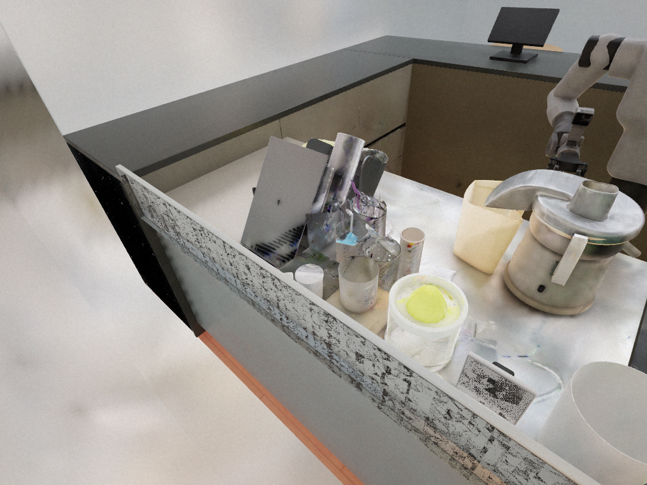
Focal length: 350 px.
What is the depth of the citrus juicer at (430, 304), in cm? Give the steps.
Actual span ≈ 15.7 cm
Edges: (391, 316), (464, 294)
Apparent span = sqrt((464 - 391)^2 + (316 - 294)^2) = 76 px
Distance from the camera = focal length * actual span / apparent span = 350 * 15.7 / 76 = 72.3 cm
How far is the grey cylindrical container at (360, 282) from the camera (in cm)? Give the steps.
Actual span ≈ 13.2 cm
Edges: (358, 255), (358, 312)
Apparent span = 312 - 255 = 57 px
Distance from the camera = focal length * actual span / apparent span = 350 * 13.2 / 57 = 81.1 cm
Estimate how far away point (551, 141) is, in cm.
108.1
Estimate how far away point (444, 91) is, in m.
2.257
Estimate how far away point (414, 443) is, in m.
0.768
